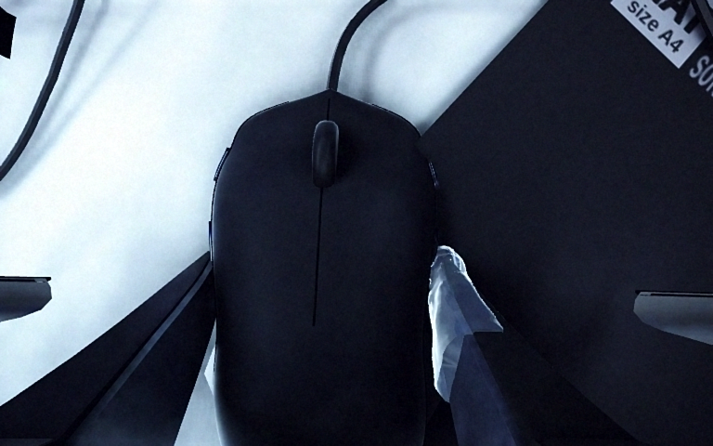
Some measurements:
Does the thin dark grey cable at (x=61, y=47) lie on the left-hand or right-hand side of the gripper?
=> left
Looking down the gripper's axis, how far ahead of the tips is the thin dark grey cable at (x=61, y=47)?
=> 48 millimeters
